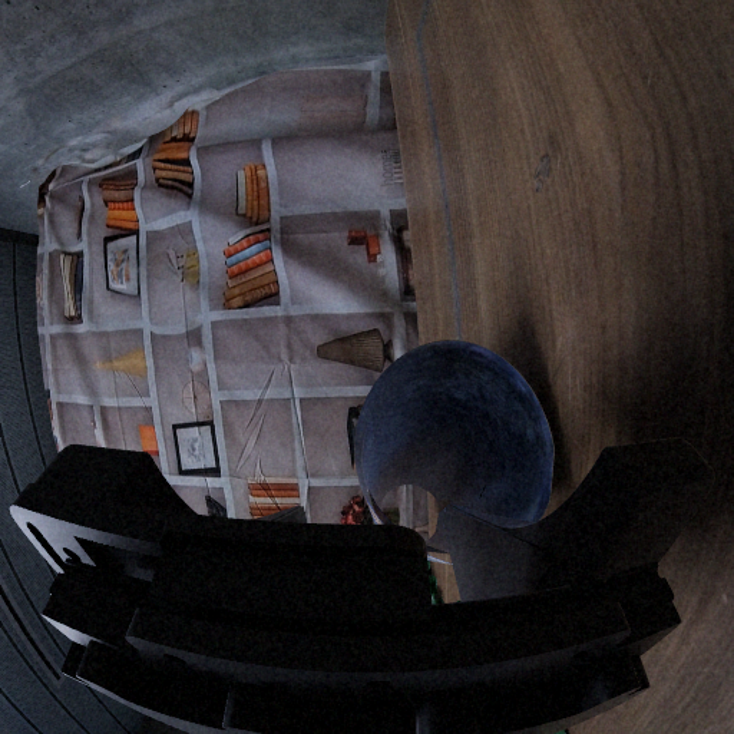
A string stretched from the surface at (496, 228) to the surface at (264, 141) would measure 56.1 cm.
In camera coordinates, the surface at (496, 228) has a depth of 24.4 cm.
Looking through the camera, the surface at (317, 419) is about 68.0 cm away.
